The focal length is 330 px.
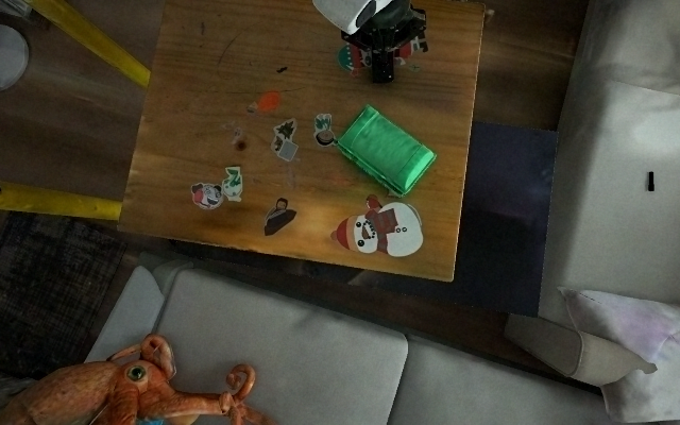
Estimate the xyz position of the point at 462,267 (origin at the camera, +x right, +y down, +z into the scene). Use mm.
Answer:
(390, 174, 1060)

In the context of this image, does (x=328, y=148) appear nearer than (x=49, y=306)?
Yes

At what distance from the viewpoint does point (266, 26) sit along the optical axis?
62.8 centimetres

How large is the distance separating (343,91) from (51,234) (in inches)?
69.88

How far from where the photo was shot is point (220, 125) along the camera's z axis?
61.4cm

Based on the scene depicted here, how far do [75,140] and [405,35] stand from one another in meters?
1.849

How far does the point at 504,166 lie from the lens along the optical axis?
42.62 inches

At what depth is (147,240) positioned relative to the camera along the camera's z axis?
1.590 metres

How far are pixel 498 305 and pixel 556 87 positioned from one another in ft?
3.629

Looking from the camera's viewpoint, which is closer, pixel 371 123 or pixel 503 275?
pixel 371 123

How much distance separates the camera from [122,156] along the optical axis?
5.405ft

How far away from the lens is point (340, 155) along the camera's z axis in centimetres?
59.0

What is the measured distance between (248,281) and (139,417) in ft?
1.782

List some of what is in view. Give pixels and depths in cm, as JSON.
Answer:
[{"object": "green treasure chest", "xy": [374, 139], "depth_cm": 48.6}]

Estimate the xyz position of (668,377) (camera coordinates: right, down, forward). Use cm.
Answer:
(88.4, 44.4, 89.6)

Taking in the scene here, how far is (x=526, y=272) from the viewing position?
3.421 ft

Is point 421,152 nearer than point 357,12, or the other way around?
point 357,12

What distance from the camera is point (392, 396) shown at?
1.035 m
